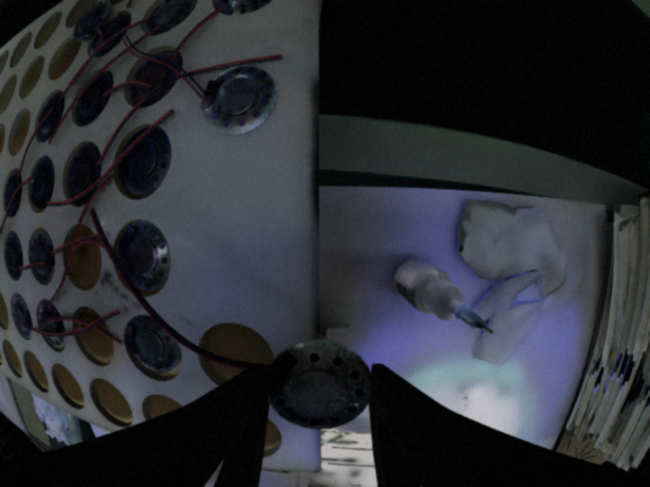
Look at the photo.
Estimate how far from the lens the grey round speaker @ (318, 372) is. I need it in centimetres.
6.8 centimetres

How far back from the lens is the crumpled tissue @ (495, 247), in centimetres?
19.5 centimetres

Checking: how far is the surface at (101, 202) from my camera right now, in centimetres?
10.1 centimetres

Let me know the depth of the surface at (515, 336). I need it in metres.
0.201 metres

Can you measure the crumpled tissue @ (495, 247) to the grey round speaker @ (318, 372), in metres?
0.187 metres

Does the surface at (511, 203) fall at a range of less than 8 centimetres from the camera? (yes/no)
no

